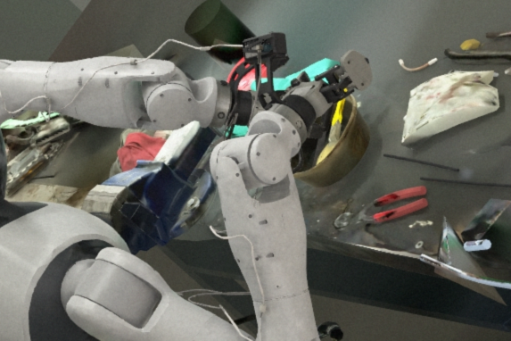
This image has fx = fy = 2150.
Prompt: Can you tell whether the stained cream rag near [466, 102] is broader than 0.08 m? Return JSON.
Response: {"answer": true}

Prompt: What depth does the camera see the stained cream rag near [466, 102] at (metres)? Return JSON.
Response: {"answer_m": 3.4}

